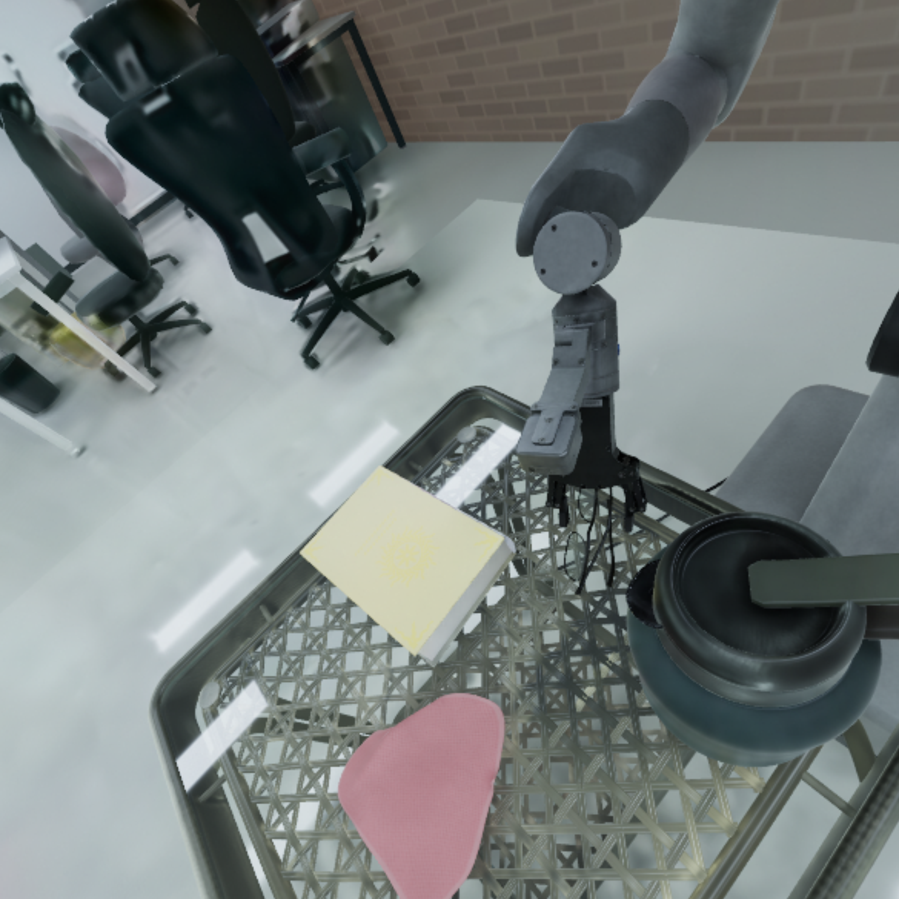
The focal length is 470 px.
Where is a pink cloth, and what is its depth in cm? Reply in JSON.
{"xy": [449, 744], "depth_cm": 43.5}
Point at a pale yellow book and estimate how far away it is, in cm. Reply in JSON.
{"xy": [381, 549], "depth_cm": 56.2}
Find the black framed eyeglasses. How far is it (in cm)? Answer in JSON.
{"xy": [589, 495], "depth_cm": 53.8}
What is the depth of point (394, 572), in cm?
53.7
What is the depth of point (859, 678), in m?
0.249
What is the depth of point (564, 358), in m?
0.391
